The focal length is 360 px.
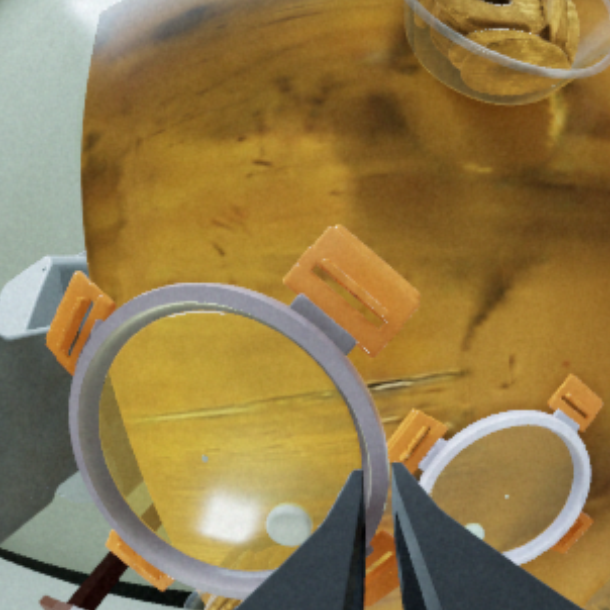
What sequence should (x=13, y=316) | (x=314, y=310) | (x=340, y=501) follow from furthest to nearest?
(x=13, y=316) > (x=314, y=310) > (x=340, y=501)

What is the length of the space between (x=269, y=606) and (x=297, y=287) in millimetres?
82

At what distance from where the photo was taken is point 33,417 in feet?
0.960

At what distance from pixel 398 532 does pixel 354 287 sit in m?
0.069

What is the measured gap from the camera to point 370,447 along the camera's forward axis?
9.6 centimetres

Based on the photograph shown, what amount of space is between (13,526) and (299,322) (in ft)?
1.151

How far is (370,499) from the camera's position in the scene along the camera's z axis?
0.096 m

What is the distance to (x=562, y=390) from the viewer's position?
16.6cm

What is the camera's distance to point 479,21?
0.398ft

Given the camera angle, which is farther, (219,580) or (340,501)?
(219,580)

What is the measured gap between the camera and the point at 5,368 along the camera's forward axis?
0.275m

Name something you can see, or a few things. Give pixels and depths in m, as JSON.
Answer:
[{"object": "ring biscuits", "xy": [526, 9], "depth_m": 0.115}, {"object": "clear lid", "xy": [243, 404], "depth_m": 0.110}, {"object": "clear biscuit container", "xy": [435, 49], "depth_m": 0.142}]

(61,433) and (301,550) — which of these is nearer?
(301,550)

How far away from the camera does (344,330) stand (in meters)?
0.103

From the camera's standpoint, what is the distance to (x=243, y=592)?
10.5 centimetres

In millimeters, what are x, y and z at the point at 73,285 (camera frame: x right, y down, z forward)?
(-87, -11, 119)

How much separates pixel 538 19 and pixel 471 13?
35mm

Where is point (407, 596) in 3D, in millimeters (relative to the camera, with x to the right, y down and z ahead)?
(23, 72, 67)
